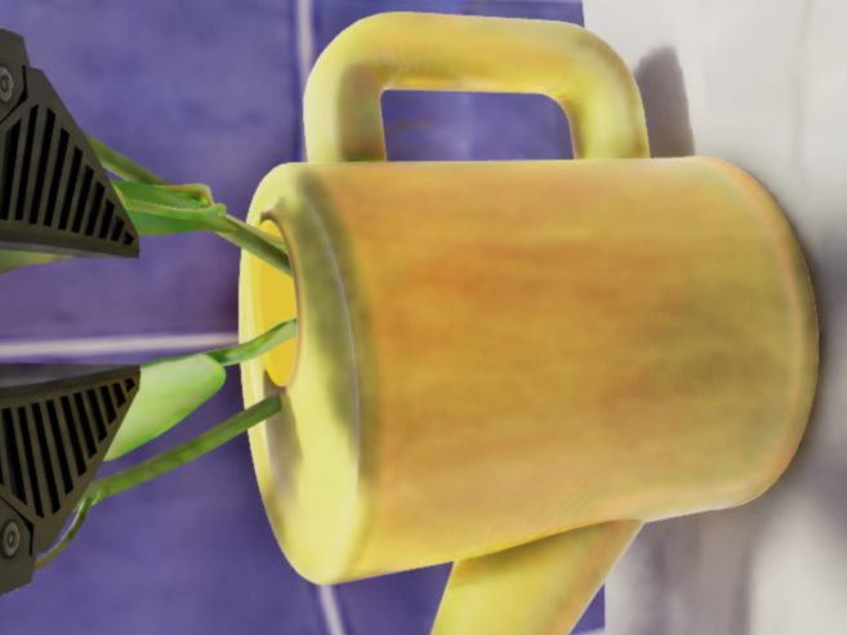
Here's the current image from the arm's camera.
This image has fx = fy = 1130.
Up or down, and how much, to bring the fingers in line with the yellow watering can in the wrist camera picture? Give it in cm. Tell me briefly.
Approximately 2.3cm down.
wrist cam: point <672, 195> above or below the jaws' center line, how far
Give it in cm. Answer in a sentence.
Go 2.7cm up.
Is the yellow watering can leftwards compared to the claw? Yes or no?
No.
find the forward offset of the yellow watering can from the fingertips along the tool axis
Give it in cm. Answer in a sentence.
The yellow watering can is 3.2cm ahead.
